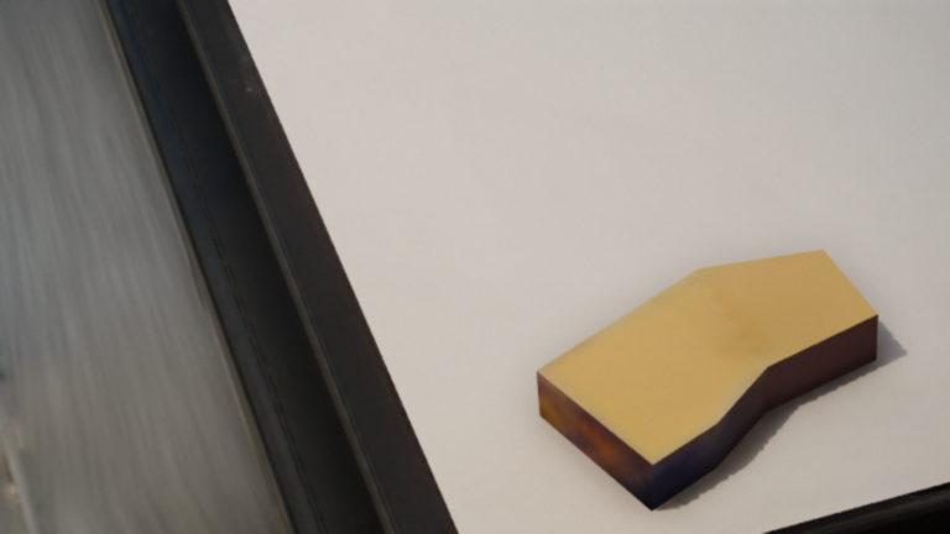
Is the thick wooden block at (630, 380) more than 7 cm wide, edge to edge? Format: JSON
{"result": false}
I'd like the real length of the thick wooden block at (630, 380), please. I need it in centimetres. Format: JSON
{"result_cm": 6.3}
